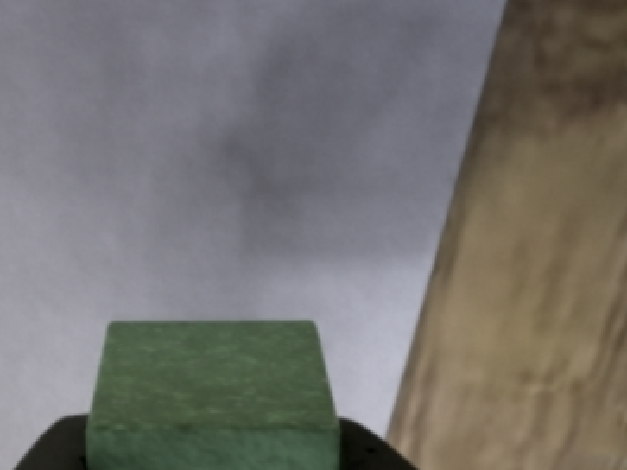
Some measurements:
Along the camera's viewing axis, the spot at (563, 415) is 0.245 m out.
In this image, the depth of the spot at (427, 317) is roughly 0.233 m.
In this photo, of the spot at (411, 401) and the spot at (380, 82), the one closer to the camera is the spot at (380, 82).
A straight line from the spot at (427, 317) to the spot at (83, 323) would be 0.075 m long.
